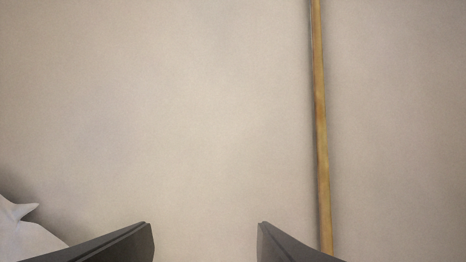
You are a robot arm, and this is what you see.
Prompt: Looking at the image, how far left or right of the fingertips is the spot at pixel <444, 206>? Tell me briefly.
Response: My estimate is 100 millimetres to the right.

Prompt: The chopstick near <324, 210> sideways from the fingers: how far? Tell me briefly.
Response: Approximately 46 millimetres to the right.

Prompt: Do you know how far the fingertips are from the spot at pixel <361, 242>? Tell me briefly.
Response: Looks like 86 millimetres.

